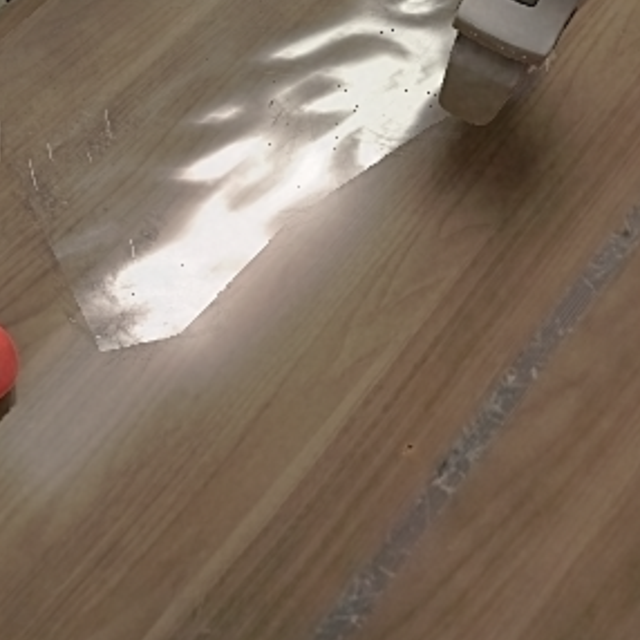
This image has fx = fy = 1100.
<question>Depth estimate for the clear plastic wrap at (193, 77), please. I need it in cm.</question>
<answer>81.7</answer>
<question>The surface at (582, 506) is how far from the camera? I need it in cm.</question>
<answer>76.5</answer>
<question>distance camera the surface at (450, 155)
I need it in cm.</question>
<answer>82.5</answer>
